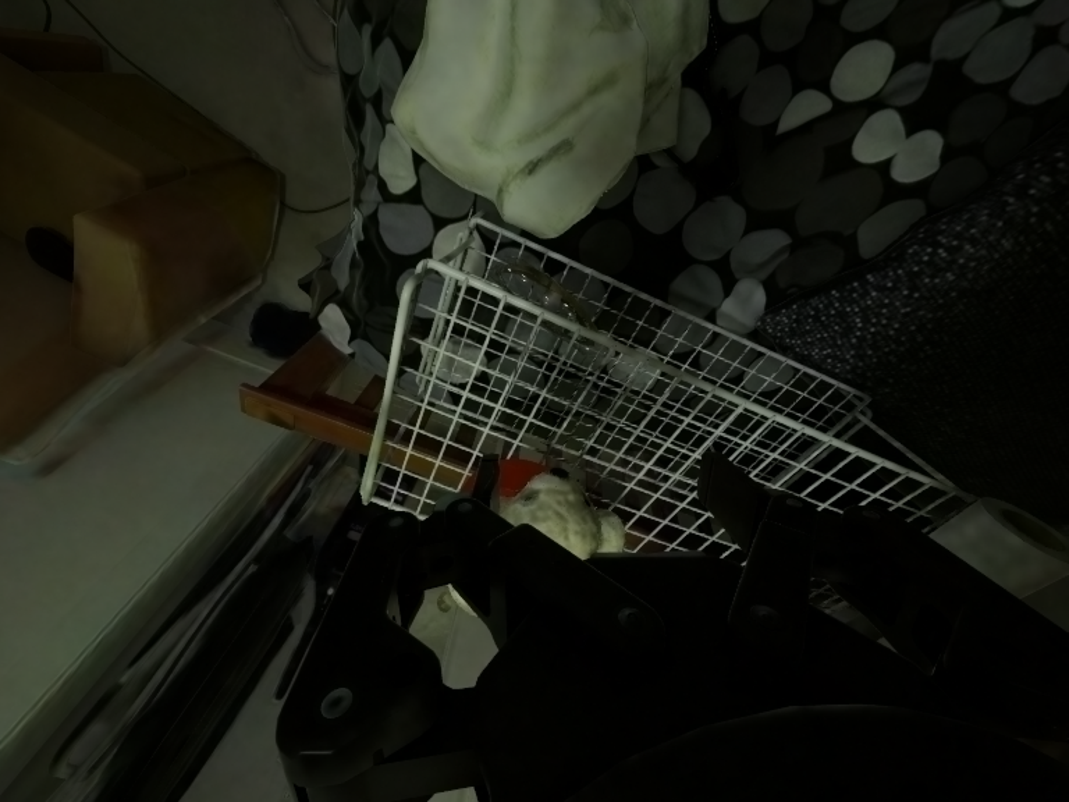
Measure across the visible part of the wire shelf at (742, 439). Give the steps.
Actual size ≈ 46.6 cm
Opposite edges: (388, 365), (953, 484)
Apparent size = √((953 − 388)² + (484 − 365)²) = 577 px
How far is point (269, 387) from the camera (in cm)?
62.9
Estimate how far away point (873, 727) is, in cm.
3.4
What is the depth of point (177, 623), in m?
1.14
